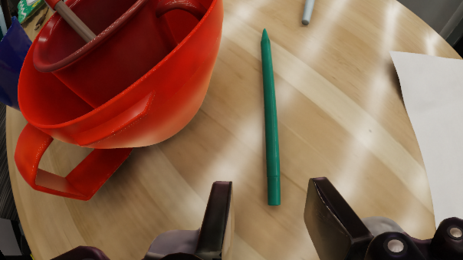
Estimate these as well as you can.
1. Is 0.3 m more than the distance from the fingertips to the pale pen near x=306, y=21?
Yep.
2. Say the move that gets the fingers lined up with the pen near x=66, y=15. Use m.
Left: 0.126 m; up: 0.094 m.
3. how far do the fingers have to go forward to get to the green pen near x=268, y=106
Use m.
0.067 m.
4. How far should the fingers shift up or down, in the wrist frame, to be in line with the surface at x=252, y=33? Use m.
Up: 0.095 m.
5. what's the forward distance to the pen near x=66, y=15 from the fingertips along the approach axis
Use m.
0.020 m.
